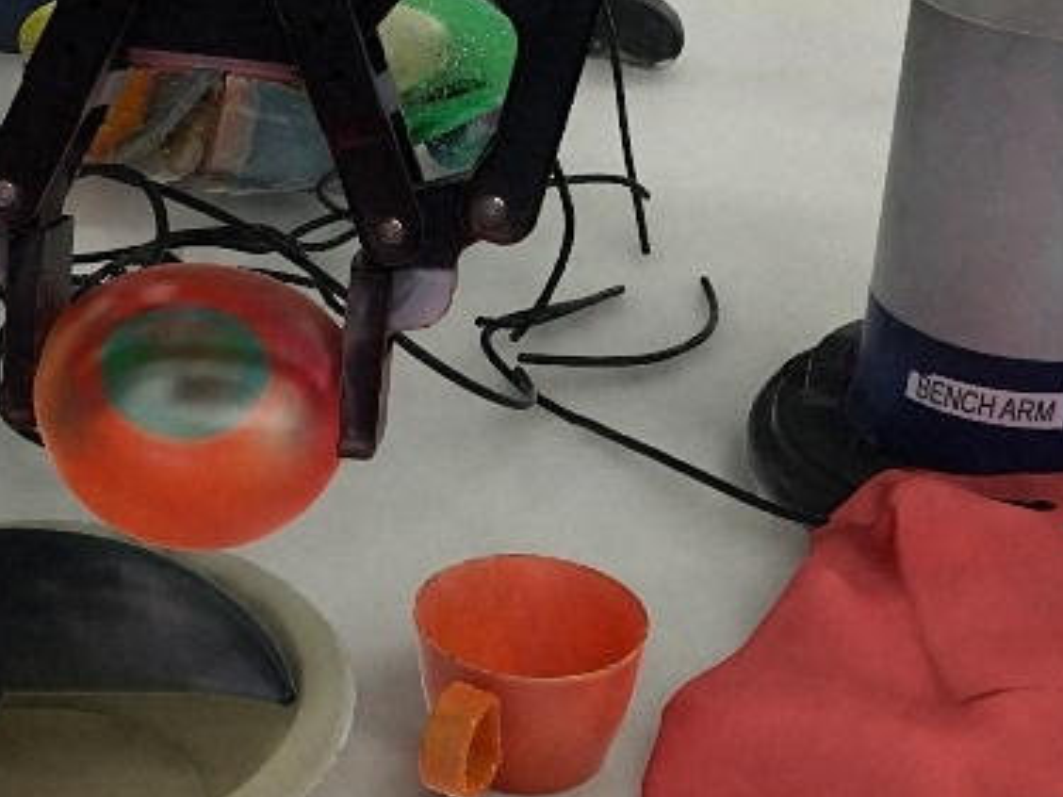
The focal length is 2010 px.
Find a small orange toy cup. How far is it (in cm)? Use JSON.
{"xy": [493, 637], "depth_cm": 53.4}
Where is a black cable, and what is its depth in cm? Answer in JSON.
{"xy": [306, 264], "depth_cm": 63.8}
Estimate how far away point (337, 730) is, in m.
0.46
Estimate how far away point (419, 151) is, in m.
0.95
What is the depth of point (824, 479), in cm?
64.1
